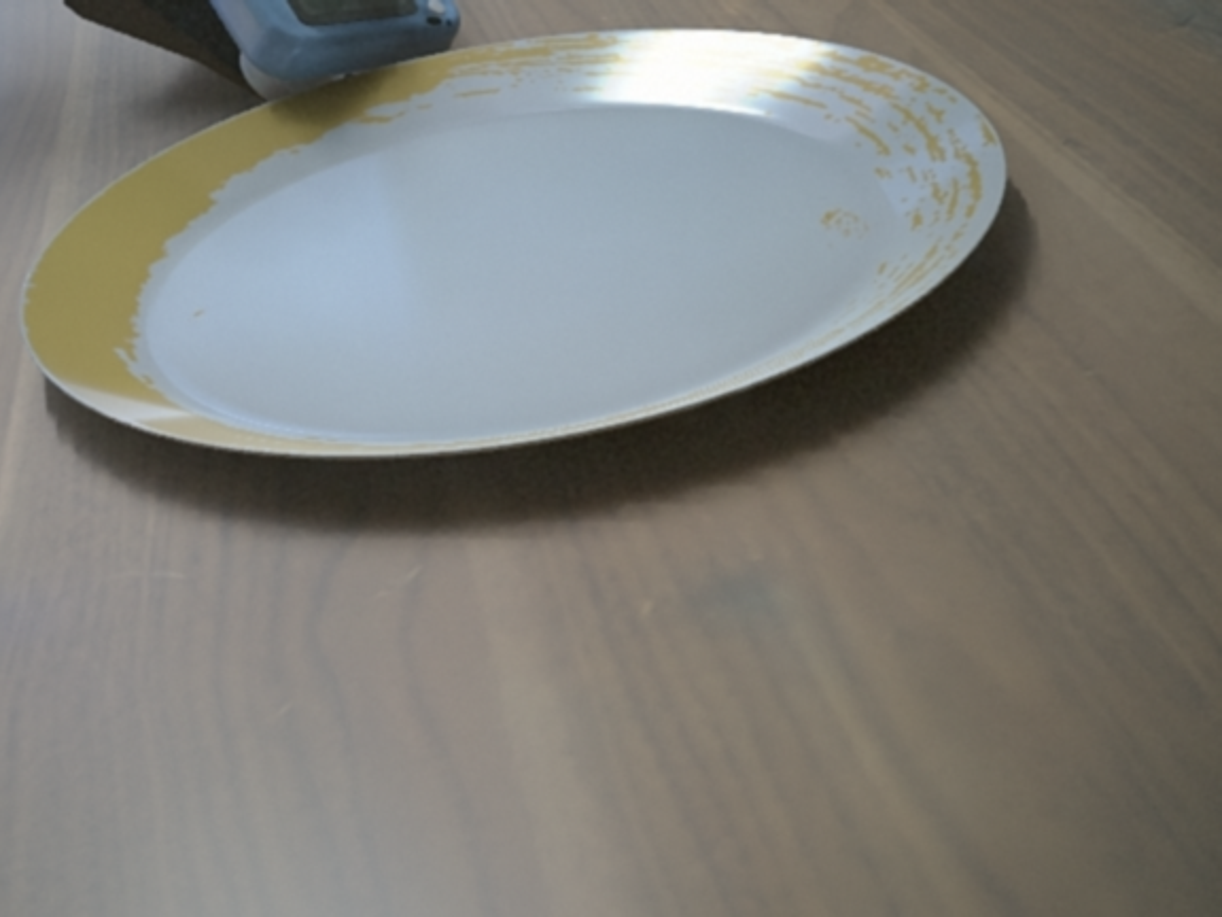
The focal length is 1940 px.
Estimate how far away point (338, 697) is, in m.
0.370
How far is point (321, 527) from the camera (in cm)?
42.5
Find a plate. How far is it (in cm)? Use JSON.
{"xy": [503, 302], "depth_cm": 49.9}
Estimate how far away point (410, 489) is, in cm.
43.2
